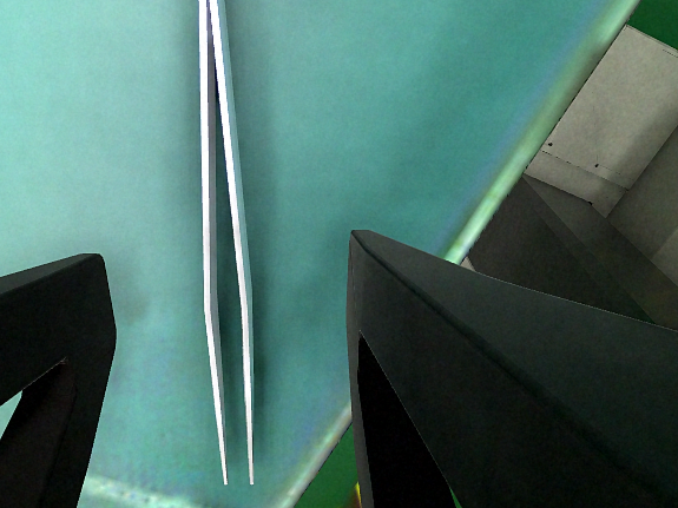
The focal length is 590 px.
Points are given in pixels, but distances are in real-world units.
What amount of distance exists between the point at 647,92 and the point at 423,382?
75.0cm

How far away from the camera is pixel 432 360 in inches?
1.41

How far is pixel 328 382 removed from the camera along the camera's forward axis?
0.114 m

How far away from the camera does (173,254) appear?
97 mm

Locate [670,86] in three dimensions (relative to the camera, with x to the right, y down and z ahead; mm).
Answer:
(369, -188, 678)

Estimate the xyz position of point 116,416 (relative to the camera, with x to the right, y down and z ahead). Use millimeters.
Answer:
(-44, 32, 115)

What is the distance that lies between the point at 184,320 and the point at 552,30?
0.075 meters

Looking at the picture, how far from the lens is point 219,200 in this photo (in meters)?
0.093

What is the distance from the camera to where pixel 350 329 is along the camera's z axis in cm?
7.5

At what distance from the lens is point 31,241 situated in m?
0.094

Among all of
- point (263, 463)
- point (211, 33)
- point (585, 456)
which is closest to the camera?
point (585, 456)

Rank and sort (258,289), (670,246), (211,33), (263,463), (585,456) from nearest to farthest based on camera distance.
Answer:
1. (585,456)
2. (211,33)
3. (258,289)
4. (263,463)
5. (670,246)

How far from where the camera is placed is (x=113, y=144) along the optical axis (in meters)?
0.087

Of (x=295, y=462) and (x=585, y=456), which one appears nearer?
(x=585, y=456)

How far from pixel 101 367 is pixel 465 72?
0.212ft

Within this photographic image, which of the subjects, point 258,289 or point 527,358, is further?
point 258,289

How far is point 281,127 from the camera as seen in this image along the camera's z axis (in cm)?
8.8

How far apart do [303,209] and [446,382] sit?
0.212 feet

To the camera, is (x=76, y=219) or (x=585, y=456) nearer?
(x=585, y=456)

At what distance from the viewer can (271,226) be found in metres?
0.096

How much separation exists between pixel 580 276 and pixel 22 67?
52.0 cm

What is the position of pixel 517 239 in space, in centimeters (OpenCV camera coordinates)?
(18.9, -1.6, 64.4)
